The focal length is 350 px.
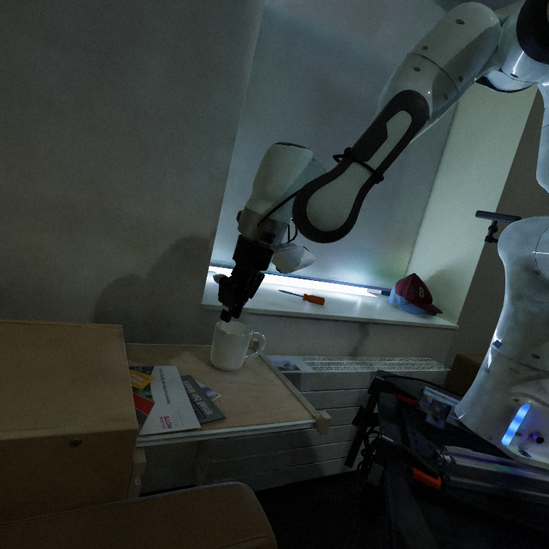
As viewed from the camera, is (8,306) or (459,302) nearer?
(8,306)

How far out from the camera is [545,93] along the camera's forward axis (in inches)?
21.14

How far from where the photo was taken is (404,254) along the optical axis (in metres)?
1.89

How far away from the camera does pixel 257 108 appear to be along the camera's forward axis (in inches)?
52.44

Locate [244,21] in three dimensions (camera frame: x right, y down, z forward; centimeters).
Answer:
(-7.6, -64.5, 88.9)

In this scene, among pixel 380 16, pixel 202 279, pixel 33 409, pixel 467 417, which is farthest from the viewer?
pixel 380 16

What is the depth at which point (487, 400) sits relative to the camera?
59.2 centimetres

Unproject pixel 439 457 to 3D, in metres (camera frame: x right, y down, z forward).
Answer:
(0.279, 0.309, 0.591)

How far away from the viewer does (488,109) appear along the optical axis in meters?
1.64

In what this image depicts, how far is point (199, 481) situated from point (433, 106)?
1.18 meters

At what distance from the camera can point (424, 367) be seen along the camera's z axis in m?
1.46

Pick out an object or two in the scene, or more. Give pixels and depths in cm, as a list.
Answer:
- dark rectangular packet (204, 408): 65.9 cm
- white mug (227, 348): 80.7 cm
- white leaflet (169, 414): 61.3 cm
- dark red baseball cap (422, 294): 162.3 cm

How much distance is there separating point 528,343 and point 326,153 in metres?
1.16

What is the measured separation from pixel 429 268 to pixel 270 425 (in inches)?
56.58

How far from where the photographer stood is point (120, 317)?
94.2cm

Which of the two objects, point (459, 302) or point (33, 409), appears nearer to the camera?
point (33, 409)

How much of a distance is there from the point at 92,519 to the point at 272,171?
53.5cm

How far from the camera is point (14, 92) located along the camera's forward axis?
0.73 metres
